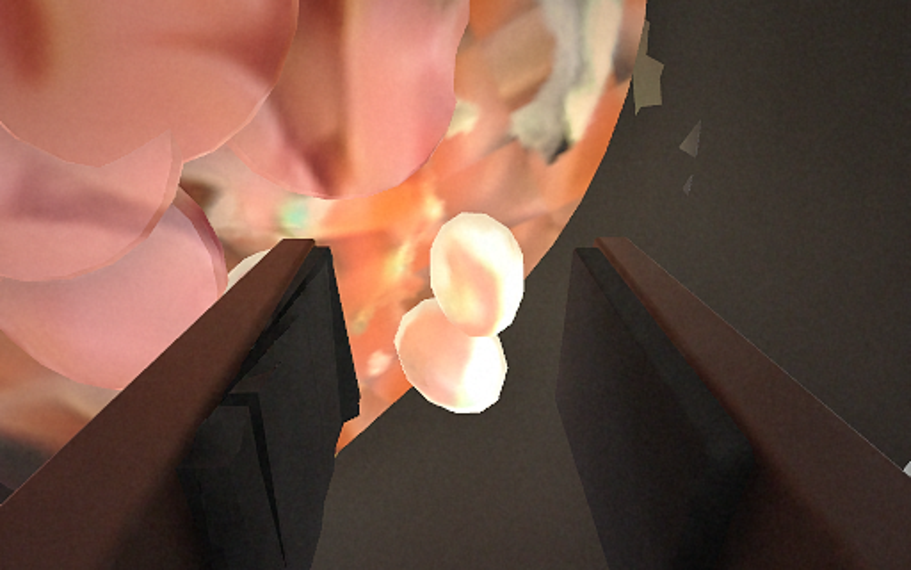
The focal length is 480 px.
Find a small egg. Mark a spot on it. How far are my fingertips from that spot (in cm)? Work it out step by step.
Where the fingertips would meet: pixel (455, 329), depth: about 6.7 cm
Small egg: pixel (465, 248), depth: about 9.1 cm
Forward = object depth - fingertip depth = 9.1 - 6.7 = 2.4 cm
Right of the fingertips: about 0.2 cm
Down from the fingertips: about -1.3 cm
Total distance = sqrt(forward^2 + right^2 + down^2) = sqrt(2.4^2 + 0.2^2 + (-1.3)^2) = 2.7 cm
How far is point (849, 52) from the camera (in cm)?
6.4
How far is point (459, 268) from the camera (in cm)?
9.1
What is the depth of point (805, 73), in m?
0.070
